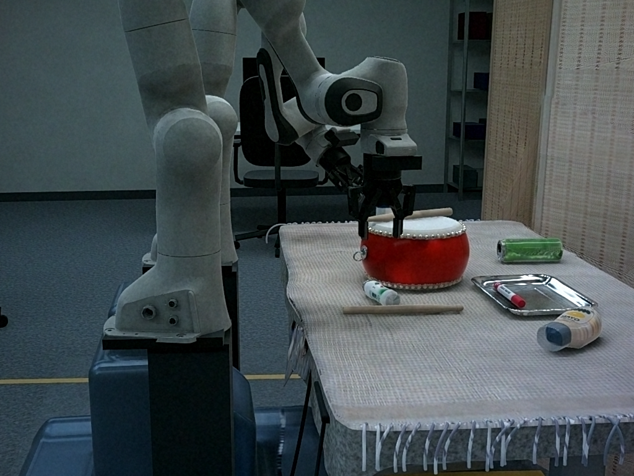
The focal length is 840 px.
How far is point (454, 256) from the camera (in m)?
1.75
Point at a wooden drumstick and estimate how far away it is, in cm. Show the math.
Location: (378, 311)
Edge pixels: (342, 310), (463, 307)
Size in the image = √((463 − 342)² + (310 − 307)²) = 121 px
Actual size ≈ 23.5 cm
Depth = focal length × actual size / size in the image = 840 × 23.5 / 121 = 163.1 cm
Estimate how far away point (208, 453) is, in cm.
148.4
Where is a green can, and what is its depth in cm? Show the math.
Location: (527, 245)
Edge pixels: (496, 250), (563, 249)
Size in the image = √((563 − 496)² + (250 − 249)²) = 67 px
Actual size ≈ 15.6 cm
Depth = focal length × actual size / size in the image = 840 × 15.6 / 67 = 195.6 cm
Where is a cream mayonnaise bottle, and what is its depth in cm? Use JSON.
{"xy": [585, 320], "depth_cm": 143.0}
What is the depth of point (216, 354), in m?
1.45
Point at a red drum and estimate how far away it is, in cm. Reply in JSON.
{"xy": [421, 244], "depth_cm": 173.1}
